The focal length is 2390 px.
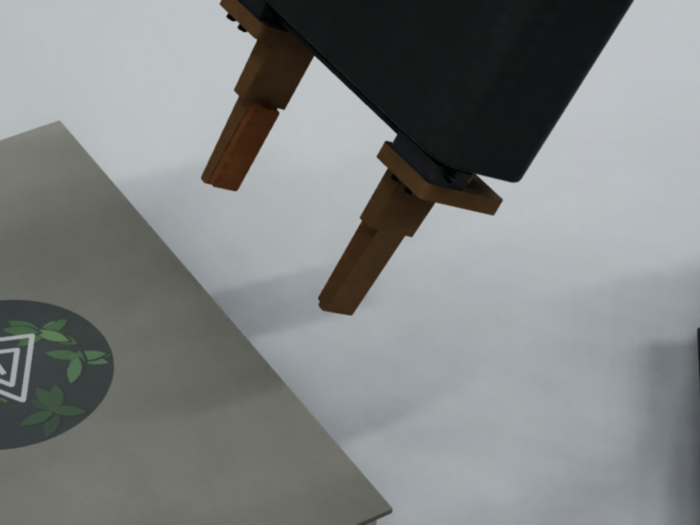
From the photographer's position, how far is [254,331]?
2.921ft

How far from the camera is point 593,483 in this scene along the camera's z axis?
834 millimetres

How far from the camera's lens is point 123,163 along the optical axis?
96.6 centimetres

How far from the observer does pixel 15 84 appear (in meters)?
1.005

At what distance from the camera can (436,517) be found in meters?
0.820

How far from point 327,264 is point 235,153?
0.075 meters

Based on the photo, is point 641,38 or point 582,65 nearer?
point 582,65

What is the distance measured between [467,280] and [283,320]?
0.074 meters

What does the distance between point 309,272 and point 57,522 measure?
18.8cm

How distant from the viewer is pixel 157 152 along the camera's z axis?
3.188 ft

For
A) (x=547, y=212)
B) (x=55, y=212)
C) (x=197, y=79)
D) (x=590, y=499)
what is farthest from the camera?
(x=197, y=79)

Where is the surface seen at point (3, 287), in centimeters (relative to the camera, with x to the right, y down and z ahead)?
(-12.3, 0.9, 85.2)

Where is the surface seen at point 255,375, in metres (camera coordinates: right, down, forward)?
(-0.032, 0.039, 0.820)

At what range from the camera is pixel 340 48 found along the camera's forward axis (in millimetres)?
808

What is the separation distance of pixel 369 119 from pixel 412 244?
0.082 meters

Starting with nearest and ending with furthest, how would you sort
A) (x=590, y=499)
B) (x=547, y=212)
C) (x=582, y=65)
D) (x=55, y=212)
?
(x=582, y=65) → (x=590, y=499) → (x=55, y=212) → (x=547, y=212)

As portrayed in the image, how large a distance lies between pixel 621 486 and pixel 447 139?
148mm

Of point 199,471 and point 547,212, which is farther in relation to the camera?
point 547,212

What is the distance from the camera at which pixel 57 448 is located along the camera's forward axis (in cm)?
79.1

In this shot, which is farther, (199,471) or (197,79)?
(197,79)

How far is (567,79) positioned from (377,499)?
0.150 meters

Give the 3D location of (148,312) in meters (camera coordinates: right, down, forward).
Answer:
(-0.071, 0.018, 0.843)

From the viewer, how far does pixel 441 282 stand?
914 mm
